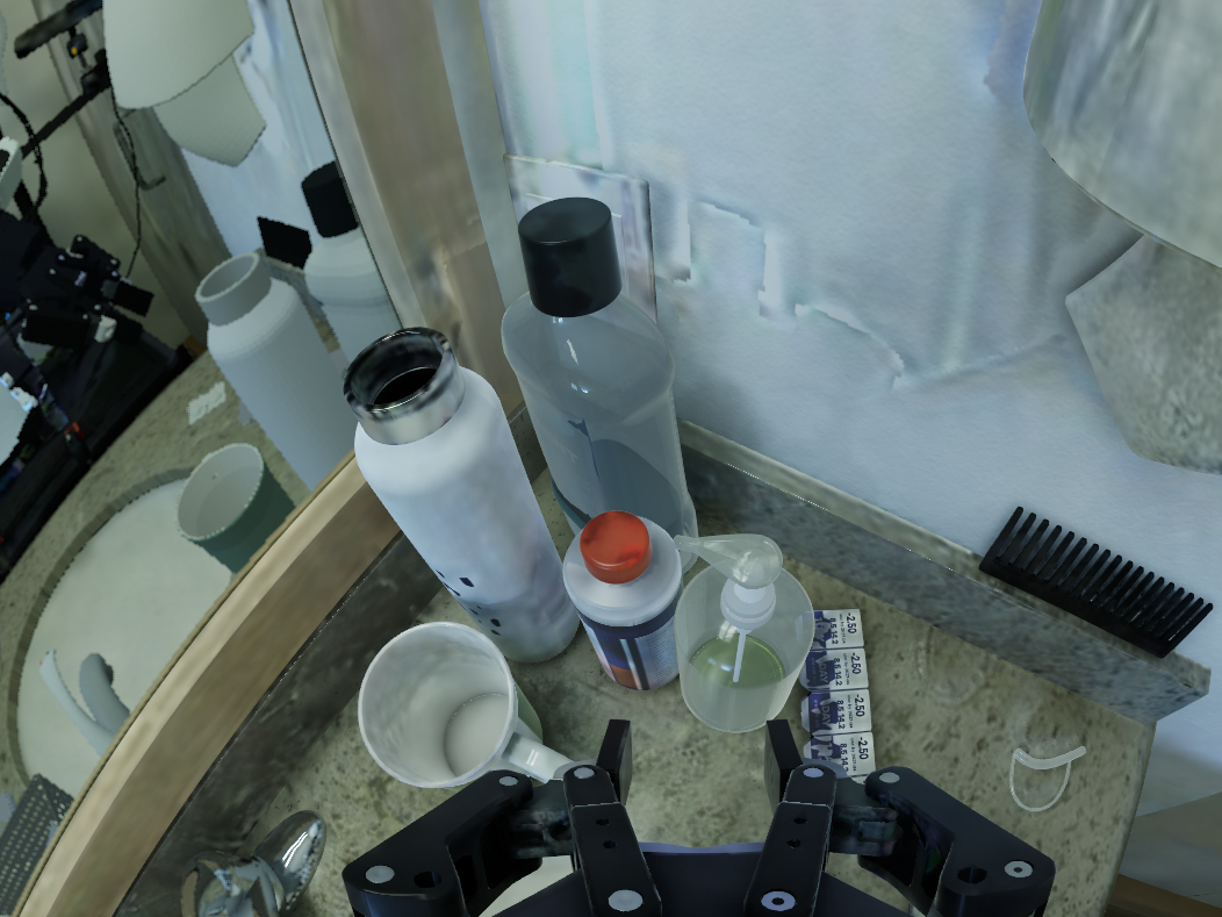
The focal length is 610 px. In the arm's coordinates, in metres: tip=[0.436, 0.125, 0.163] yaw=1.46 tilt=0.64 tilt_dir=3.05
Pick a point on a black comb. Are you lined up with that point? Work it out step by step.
Black comb: pixel (1166, 642)
Going straight down, the gripper lands at: (700, 804)
Error right in the image ≈ 0.299 m
Error up in the image ≈ 0.053 m
Image right, in the arm's axes = (cos(yaw), sin(yaw)) = (cos(1.46), sin(1.46)) = (0.111, 0.994)
Image up, in the arm's axes = (-sin(yaw), cos(yaw)) = (-0.994, 0.111)
Move = error right × image right + error up × image up = 0.299 × (0.111, 0.994) + 0.053 × (-0.994, 0.111) = (-0.019, 0.303) m
Target = tip + move = (0.436, 0.125) + (-0.019, 0.303) = (0.417, 0.428) m
Distance to move = √((-0.019)² + 0.303²) = 0.304 m
Lined up (within 0.02 m)? 0.304 ≥ 0.02, so no
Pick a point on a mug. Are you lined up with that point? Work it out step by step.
Mug: pixel (462, 687)
Going straight down, the gripper lands at: (700, 804)
Error right in the image ≈ -0.156 m
Error up in the image ≈ 0.065 m
Image right, in the arm's axes = (cos(yaw), sin(yaw)) = (cos(1.46), sin(1.46)) = (0.111, 0.994)
Image up, in the arm's axes = (-sin(yaw), cos(yaw)) = (-0.994, 0.111)
Move = error right × image right + error up × image up = -0.156 × (0.111, 0.994) + 0.065 × (-0.994, 0.111) = (-0.082, -0.148) m
Target = tip + move = (0.436, 0.125) + (-0.082, -0.148) = (0.354, -0.023) m
Distance to move = √((-0.082)² + (-0.148)²) = 0.169 m
Lined up (within 0.02 m)? 0.169 ≥ 0.02, so no
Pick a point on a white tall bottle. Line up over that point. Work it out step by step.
White tall bottle: pixel (448, 459)
Going straight down, the gripper lands at: (700, 804)
Error right in the image ≈ -0.102 m
Error up in the image ≈ 0.104 m
Image right, in the arm's axes = (cos(yaw), sin(yaw)) = (cos(1.46), sin(1.46)) = (0.111, 0.994)
Image up, in the arm's axes = (-sin(yaw), cos(yaw)) = (-0.994, 0.111)
Move = error right × image right + error up × image up = -0.102 × (0.111, 0.994) + 0.104 × (-0.994, 0.111) = (-0.115, -0.090) m
Target = tip + move = (0.436, 0.125) + (-0.115, -0.090) = (0.321, 0.035) m
Distance to move = √((-0.115)² + (-0.090)²) = 0.146 m
Lined up before the move (within 0.02 m)? 0.146 ≥ 0.02, so no
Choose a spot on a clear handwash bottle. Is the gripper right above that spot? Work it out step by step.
Clear handwash bottle: pixel (731, 670)
Going straight down, the gripper lands at: (700, 804)
Error right in the image ≈ 0.014 m
Error up in the image ≈ 0.053 m
Image right, in the arm's axes = (cos(yaw), sin(yaw)) = (cos(1.46), sin(1.46)) = (0.111, 0.994)
Image up, in the arm's axes = (-sin(yaw), cos(yaw)) = (-0.994, 0.111)
Move = error right × image right + error up × image up = 0.014 × (0.111, 0.994) + 0.053 × (-0.994, 0.111) = (-0.051, 0.020) m
Target = tip + move = (0.436, 0.125) + (-0.051, 0.020) = (0.385, 0.145) m
Distance to move = √((-0.051)² + 0.020²) = 0.055 m
Lined up (within 0.02 m)? 0.055 ≥ 0.02, so no
